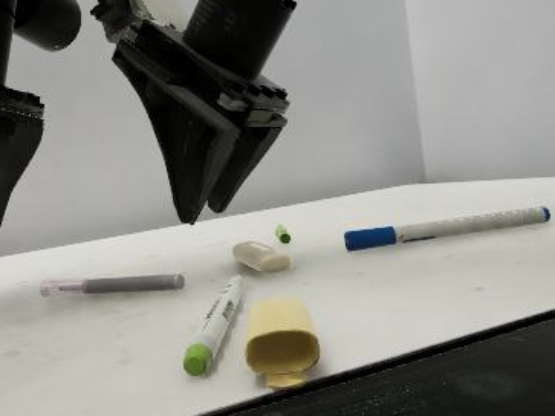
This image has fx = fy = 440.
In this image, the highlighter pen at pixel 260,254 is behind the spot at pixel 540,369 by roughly 168 millimetres.
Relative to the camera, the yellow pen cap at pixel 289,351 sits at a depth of 156 millimetres.
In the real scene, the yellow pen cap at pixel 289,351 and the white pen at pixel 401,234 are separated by 203 millimetres, point to point.
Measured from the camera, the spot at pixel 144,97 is 286 millimetres away.
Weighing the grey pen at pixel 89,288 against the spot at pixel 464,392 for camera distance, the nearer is the spot at pixel 464,392.
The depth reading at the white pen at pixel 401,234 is 339 millimetres.
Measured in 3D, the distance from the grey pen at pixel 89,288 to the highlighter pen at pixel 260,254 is 125 millimetres.
